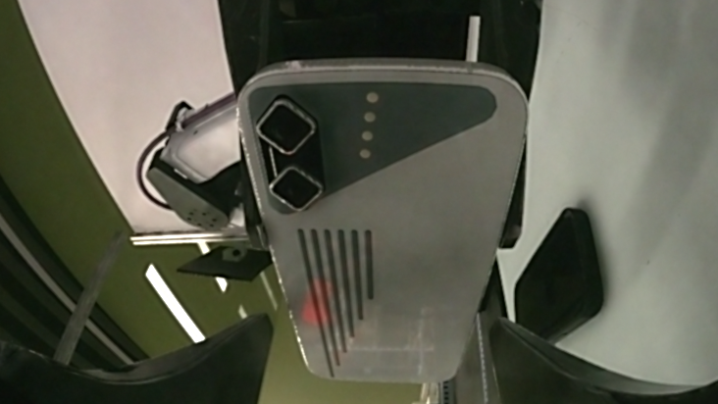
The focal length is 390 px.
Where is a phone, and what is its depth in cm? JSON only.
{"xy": [357, 158], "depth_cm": 9.3}
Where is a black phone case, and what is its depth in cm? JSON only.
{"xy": [593, 307], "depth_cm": 19.8}
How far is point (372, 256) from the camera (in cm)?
11.8
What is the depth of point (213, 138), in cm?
31.1
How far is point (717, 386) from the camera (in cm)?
3.6
